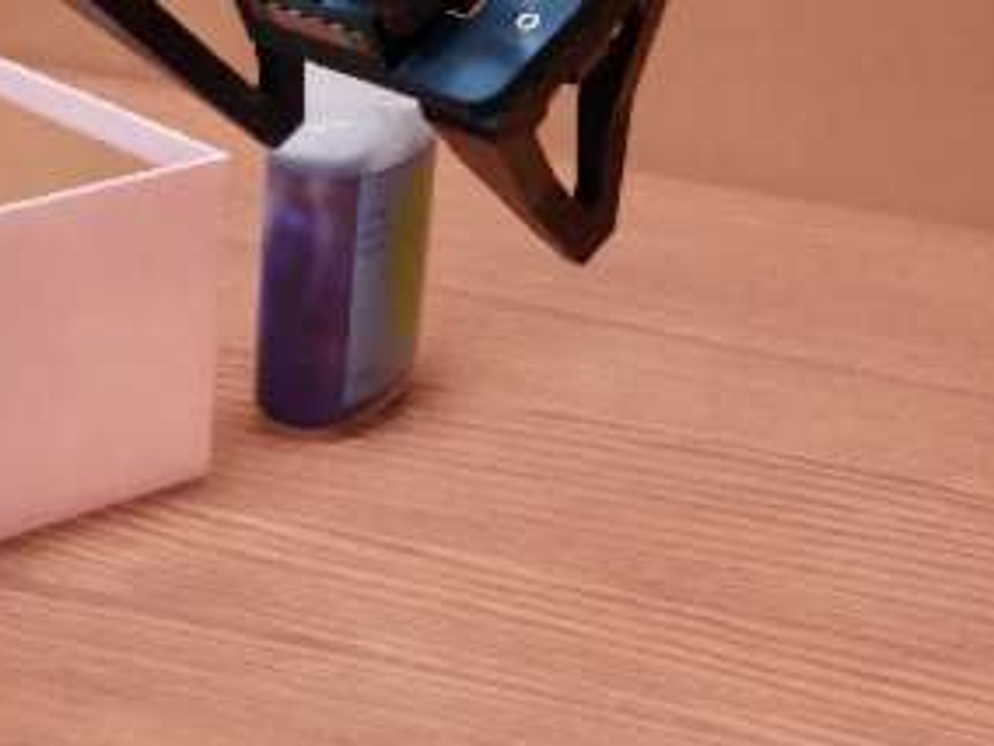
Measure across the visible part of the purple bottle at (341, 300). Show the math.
Real size: about 10.3 cm
Edge pixels: (334, 427), (354, 105)
Size in pixels = sqrt((354 - 334)^2 + (427 - 105)^2) = 323 px
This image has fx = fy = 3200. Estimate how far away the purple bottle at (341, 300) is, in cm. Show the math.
Distance from the camera = focal length * real size / size in pixels = 3200 * 10.3 / 323 = 102.0 cm
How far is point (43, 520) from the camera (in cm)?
93.7
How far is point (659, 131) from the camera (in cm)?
126.0
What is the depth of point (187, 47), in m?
0.74
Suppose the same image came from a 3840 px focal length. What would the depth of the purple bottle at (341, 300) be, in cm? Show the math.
Distance from the camera = focal length * real size / size in pixels = 3840 * 10.3 / 323 = 122.5 cm
